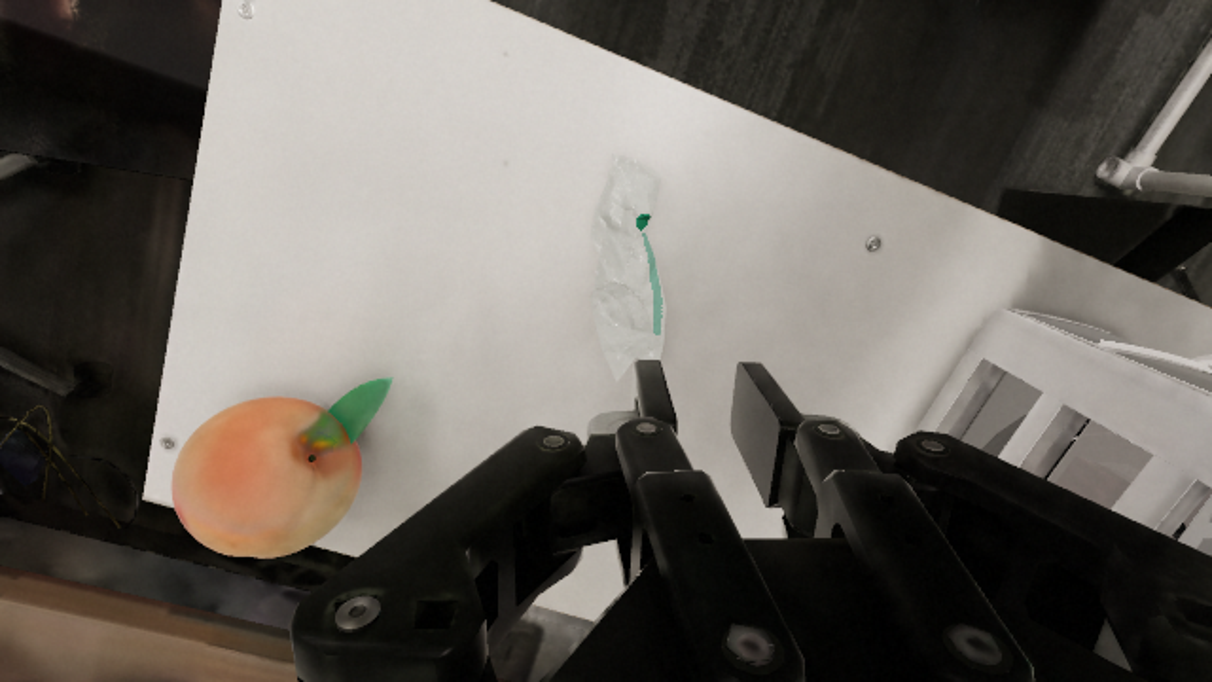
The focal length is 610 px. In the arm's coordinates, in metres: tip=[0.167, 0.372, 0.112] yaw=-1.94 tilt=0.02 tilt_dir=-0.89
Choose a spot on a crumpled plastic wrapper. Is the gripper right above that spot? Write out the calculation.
Crumpled plastic wrapper: pixel (639, 334)
Spot straight below the gripper: (647, 284)
Error right in the picture ≈ -0.003 m
Error up in the picture ≈ -0.026 m
Picture right, in the arm's axes = (cos(yaw), sin(yaw)) = (cos(-1.94), sin(-1.94)) = (-0.361, -0.933)
Picture up, in the arm's axes = (-sin(yaw), cos(yaw)) = (0.933, -0.361)
Move = error right × picture right + error up × picture up = -0.003 × (-0.361, -0.933) + (-0.026) × (0.933, -0.361) = (-0.023, 0.012) m
Goal = tip + move = (0.167, 0.372) + (-0.023, 0.012) = (0.144, 0.384) m
Length of the move = √((-0.023)² + 0.012²) = 0.026 m
Lined up (within 0.02 m)? 0.026 ≥ 0.02, so no
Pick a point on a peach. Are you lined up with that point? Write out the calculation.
Peach: pixel (245, 493)
Spot straight below the gripper: (647, 284)
Error right in the picture ≈ -0.168 m
Error up in the picture ≈ -0.077 m
Picture right, in the arm's axes = (cos(yaw), sin(yaw)) = (cos(-1.94), sin(-1.94)) = (-0.361, -0.933)
Picture up, in the arm's axes = (-sin(yaw), cos(yaw)) = (0.933, -0.361)
Move = error right × picture right + error up × picture up = -0.168 × (-0.361, -0.933) + (-0.077) × (0.933, -0.361) = (-0.011, 0.185) m
Goal = tip + move = (0.167, 0.372) + (-0.011, 0.185) = (0.156, 0.557) m
Length of the move = √((-0.011)² + 0.185²) = 0.185 m
Lined up (within 0.02 m)? 0.185 ≥ 0.02, so no
